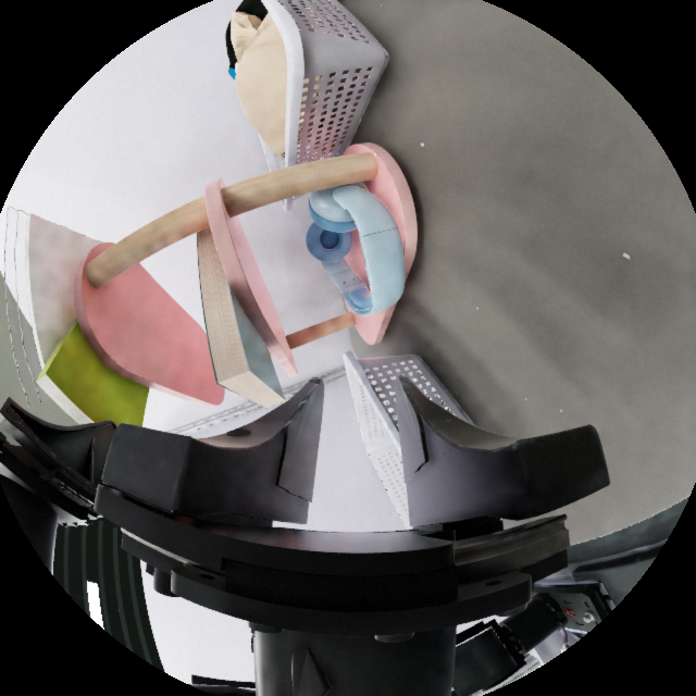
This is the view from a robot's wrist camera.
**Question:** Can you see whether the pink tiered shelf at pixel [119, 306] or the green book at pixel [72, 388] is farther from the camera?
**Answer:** The pink tiered shelf.

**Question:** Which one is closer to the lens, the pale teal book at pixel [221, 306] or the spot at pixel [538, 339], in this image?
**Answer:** The spot at pixel [538, 339].

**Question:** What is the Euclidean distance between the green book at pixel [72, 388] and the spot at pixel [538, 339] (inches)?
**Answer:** 14.7in.

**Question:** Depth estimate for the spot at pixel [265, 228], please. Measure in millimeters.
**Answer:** 521mm.

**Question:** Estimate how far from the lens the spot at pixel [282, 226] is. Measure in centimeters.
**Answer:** 53.3cm.

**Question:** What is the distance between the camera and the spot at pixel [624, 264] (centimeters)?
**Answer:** 6.9cm.

